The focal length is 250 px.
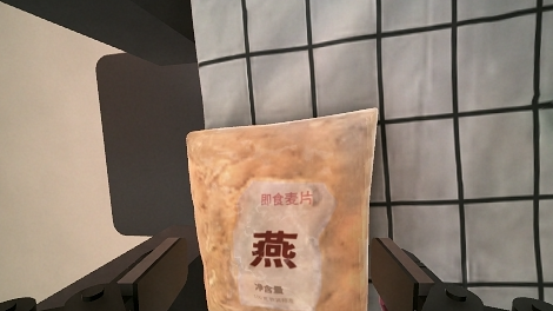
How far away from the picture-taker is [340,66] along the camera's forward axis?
141mm

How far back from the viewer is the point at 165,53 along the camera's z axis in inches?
18.62

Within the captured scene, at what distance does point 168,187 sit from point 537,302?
0.86 m

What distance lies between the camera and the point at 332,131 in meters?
0.13

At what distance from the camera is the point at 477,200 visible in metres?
0.13

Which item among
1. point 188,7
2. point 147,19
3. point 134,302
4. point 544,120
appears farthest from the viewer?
point 188,7

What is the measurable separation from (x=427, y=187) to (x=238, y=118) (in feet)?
0.40

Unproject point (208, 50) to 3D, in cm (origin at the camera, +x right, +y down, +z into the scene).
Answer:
(-4.3, -6.7, 15.8)

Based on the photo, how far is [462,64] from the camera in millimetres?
129

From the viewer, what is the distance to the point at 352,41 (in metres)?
0.14

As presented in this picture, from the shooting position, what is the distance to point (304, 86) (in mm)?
145

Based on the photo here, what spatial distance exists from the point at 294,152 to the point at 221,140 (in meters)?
0.04

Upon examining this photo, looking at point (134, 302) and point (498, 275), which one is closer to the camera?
point (134, 302)

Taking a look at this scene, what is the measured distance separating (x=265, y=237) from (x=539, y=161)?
152mm

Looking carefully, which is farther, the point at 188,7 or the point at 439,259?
the point at 188,7

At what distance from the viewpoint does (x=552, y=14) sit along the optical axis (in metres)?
0.12

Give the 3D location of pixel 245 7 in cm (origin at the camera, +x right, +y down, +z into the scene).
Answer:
(-1.9, -8.9, 15.0)

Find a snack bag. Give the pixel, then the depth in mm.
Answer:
(265, 250), 129 mm
